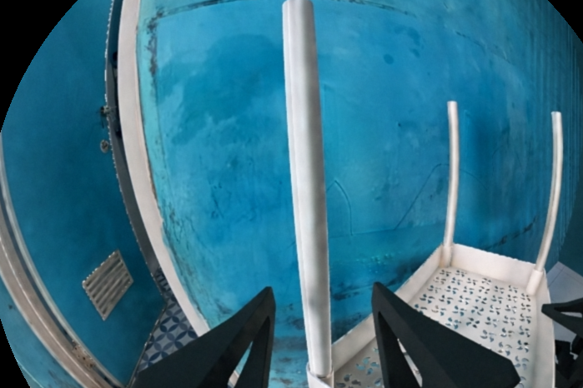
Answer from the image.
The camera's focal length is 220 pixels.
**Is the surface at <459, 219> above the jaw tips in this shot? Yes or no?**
yes

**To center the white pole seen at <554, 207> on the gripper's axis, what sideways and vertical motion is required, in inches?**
12.5 right, then 0.9 up

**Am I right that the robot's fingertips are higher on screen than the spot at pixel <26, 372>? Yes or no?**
yes

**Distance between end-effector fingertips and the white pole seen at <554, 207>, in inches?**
13.0

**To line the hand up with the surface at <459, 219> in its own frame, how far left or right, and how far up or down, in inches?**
12.1 right, then 3.8 down

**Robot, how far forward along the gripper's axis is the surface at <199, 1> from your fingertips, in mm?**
205

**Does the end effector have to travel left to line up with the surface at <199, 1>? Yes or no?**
yes

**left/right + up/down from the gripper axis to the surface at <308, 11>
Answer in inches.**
0.3 left, then 5.4 up

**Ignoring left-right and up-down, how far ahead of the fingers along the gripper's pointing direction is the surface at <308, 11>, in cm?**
2.8

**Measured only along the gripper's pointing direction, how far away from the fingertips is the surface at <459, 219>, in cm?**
30.1

